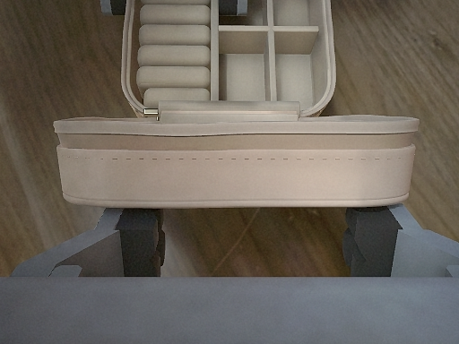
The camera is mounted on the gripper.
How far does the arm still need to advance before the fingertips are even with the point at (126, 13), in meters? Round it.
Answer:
The point at (126, 13): 0.12 m.
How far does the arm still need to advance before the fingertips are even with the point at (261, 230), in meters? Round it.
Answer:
The point at (261, 230): 0.09 m.
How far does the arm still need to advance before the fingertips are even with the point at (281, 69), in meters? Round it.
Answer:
The point at (281, 69): 0.13 m.
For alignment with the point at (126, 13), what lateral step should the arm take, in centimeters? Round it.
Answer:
Probably 6 cm to the left.
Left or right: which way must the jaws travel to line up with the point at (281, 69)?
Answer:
My answer: right.
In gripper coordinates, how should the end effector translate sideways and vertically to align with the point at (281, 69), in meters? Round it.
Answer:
You'd move 0.02 m to the right and 0.02 m up.
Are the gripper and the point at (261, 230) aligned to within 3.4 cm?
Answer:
nope
